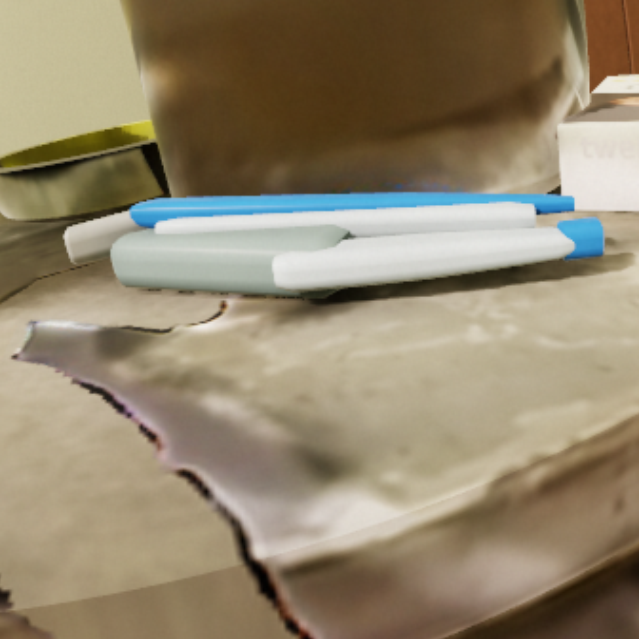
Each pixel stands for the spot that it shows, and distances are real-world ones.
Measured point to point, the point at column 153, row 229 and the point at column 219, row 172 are 0.02 m apart.
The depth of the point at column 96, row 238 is 0.13 m.
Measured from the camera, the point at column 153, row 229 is 0.13 m away.
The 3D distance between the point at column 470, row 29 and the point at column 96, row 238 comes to 0.09 m.
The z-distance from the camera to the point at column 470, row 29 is 0.12 m.
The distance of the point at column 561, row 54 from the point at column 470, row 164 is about 0.04 m.
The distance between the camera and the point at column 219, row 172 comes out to 0.14 m.
